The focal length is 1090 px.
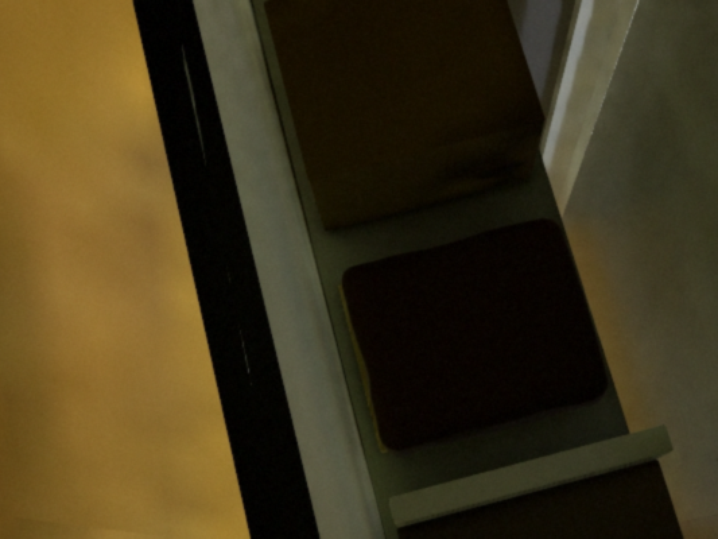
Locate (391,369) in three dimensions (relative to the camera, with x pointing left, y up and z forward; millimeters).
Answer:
(-34, -105, 1148)

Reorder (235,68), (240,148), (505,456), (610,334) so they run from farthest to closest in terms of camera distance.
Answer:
(610,334), (505,456), (235,68), (240,148)

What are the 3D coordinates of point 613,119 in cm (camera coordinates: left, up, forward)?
(-41.5, 24.5, 177.8)

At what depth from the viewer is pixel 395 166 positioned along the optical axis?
117.5cm

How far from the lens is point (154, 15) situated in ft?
1.829

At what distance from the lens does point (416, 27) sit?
1.193m

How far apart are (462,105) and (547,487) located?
406 millimetres

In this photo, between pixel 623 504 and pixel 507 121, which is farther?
pixel 507 121

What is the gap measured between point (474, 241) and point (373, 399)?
20.1 centimetres

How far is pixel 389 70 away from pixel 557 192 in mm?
1399

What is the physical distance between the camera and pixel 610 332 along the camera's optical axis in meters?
2.213

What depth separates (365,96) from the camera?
117.5cm

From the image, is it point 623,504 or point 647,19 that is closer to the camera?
point 623,504

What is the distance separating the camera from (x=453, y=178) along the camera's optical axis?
4.125 feet

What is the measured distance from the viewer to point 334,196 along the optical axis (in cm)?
121.6

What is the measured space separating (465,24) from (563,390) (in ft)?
1.336

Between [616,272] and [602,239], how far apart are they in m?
0.076

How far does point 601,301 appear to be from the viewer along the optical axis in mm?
2226

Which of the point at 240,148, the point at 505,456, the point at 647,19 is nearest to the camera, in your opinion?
the point at 240,148

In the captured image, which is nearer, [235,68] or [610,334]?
[235,68]

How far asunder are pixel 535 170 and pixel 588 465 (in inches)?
16.94

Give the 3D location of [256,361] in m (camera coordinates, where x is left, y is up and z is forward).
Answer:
(0.047, -0.043, 0.506)

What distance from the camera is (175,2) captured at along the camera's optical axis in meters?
0.559
